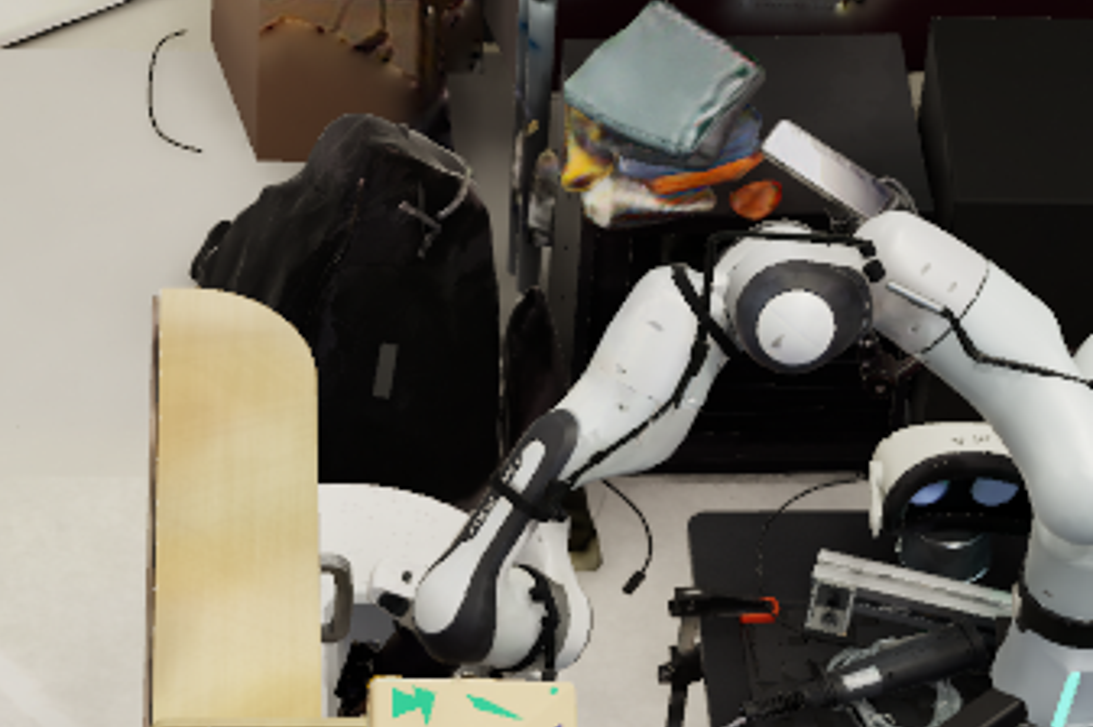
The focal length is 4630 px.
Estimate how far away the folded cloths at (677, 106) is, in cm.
573.9
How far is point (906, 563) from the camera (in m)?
4.693
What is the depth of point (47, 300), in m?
6.075
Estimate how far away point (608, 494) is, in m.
5.788
